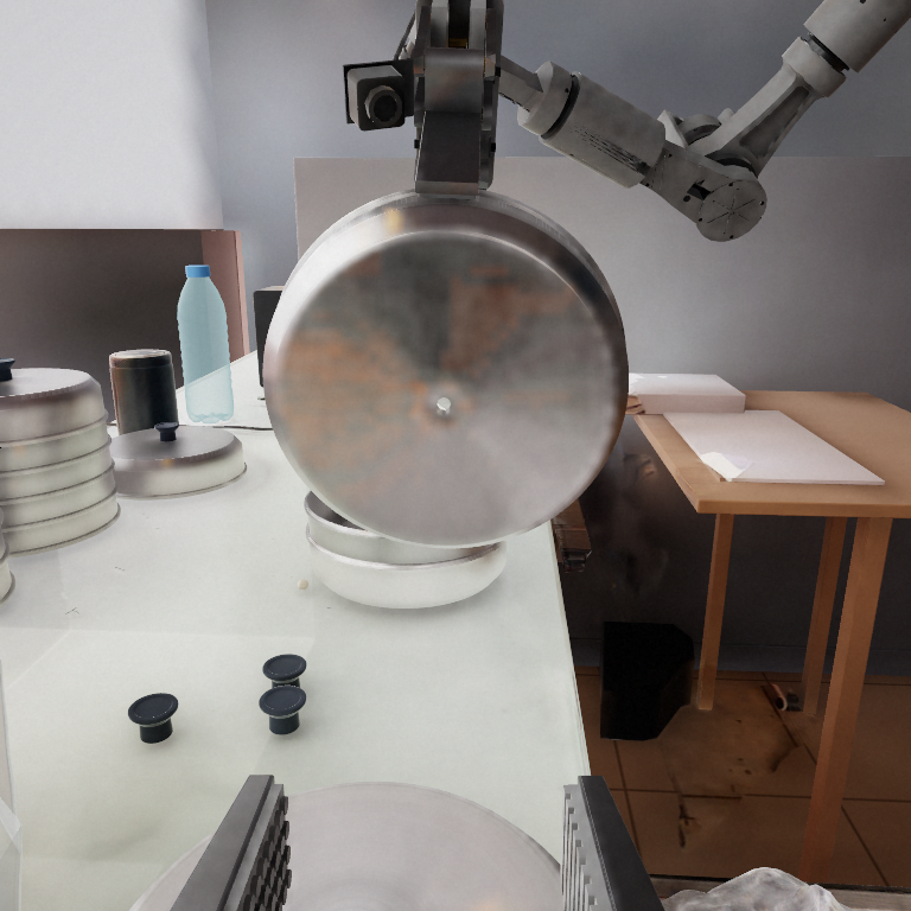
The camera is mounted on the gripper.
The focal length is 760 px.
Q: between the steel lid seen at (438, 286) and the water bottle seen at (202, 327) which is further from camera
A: I'd go with the water bottle.
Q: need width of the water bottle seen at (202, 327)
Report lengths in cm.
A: I'd put it at 6.0cm.
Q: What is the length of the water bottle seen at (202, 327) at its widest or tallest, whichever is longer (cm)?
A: around 19.1cm
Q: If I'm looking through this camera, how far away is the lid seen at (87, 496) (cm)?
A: The depth is 64.4cm.
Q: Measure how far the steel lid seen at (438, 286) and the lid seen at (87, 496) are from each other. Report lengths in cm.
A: Somewhere around 48.4cm.
